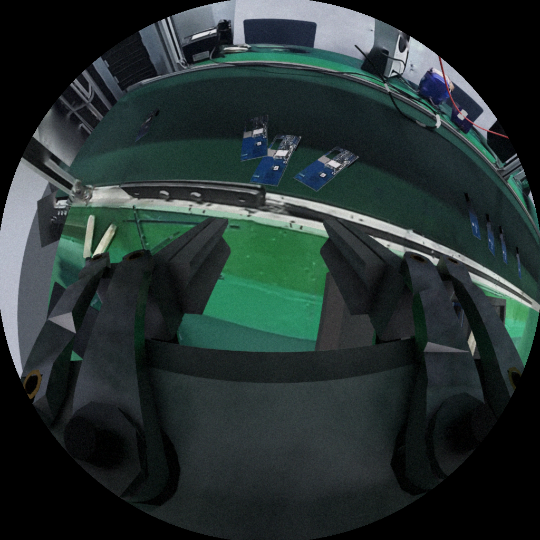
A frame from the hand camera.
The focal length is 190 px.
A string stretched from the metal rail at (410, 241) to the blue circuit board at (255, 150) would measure 9.3 in.
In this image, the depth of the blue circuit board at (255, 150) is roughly 8.3 in.
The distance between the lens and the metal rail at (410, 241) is 7.7 in.
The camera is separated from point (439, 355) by 0.7 in.
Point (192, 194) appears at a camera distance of 7.8 in.
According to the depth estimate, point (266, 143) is 8.3 in from the camera.
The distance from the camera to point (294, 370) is 0.9 in.
